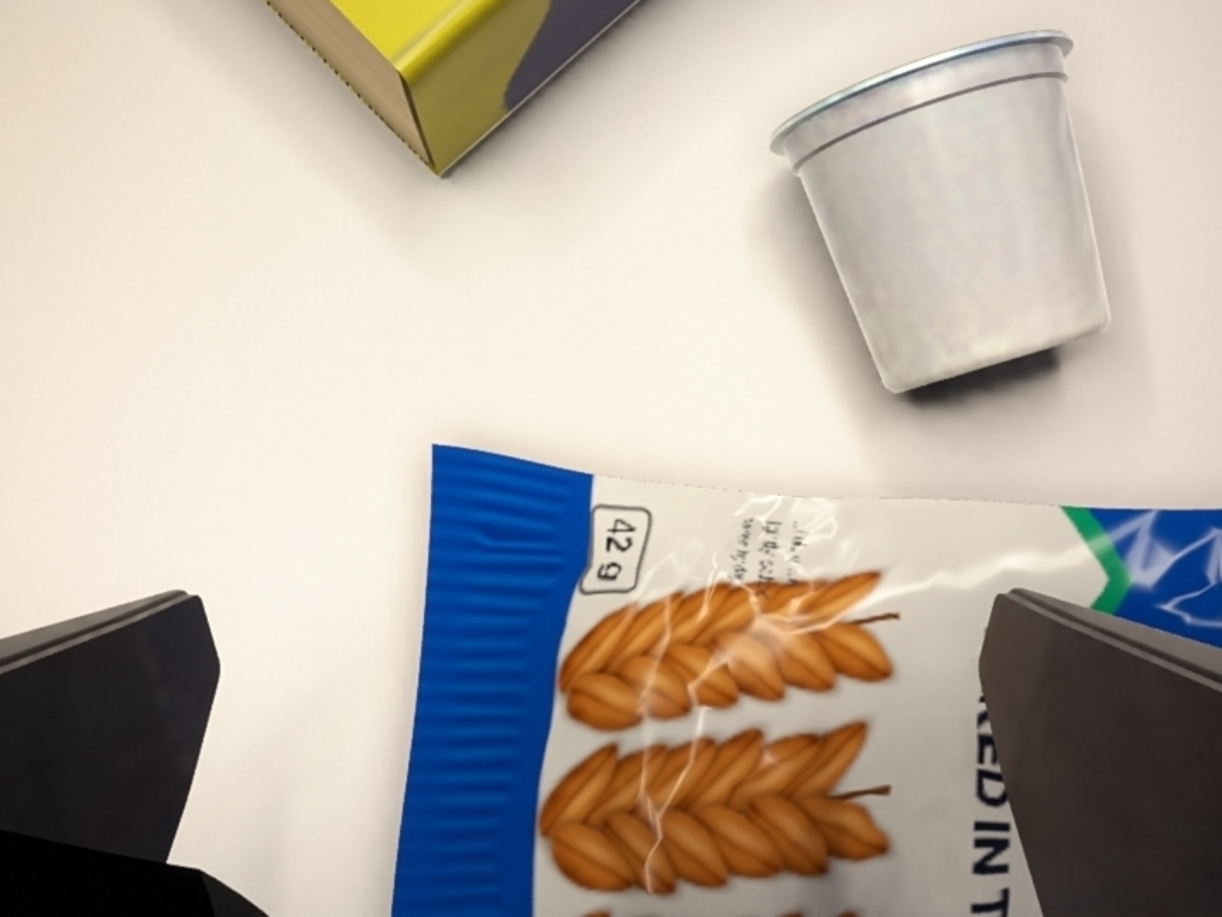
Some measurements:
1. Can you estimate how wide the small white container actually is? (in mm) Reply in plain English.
The width across the small white container works out to 40 mm.
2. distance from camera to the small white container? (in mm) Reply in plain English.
The small white container sits 213 mm from the camera.
